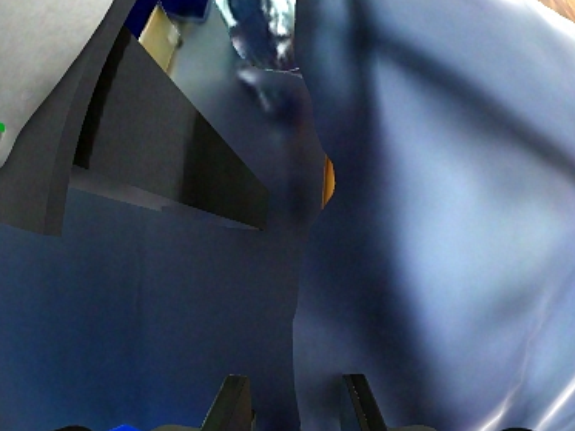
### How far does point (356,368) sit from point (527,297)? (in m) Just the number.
0.066

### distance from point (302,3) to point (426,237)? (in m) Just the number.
0.109

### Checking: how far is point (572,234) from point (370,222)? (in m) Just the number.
0.090

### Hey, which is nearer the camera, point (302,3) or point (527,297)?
point (527,297)

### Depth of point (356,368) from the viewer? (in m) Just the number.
0.077

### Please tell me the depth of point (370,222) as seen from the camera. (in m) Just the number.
0.080

